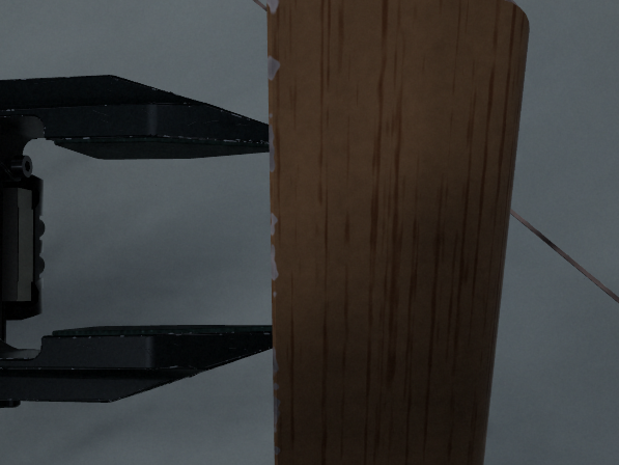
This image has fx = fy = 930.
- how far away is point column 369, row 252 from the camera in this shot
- Approx. 9.3 centimetres.
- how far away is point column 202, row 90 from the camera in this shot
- Approx. 53.0 centimetres.
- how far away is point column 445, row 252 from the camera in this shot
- Approx. 9.3 centimetres.
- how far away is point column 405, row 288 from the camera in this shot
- Approx. 9.5 centimetres.
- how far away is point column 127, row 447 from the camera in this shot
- Approx. 36.3 centimetres.
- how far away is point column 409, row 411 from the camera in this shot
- Approx. 10.1 centimetres.
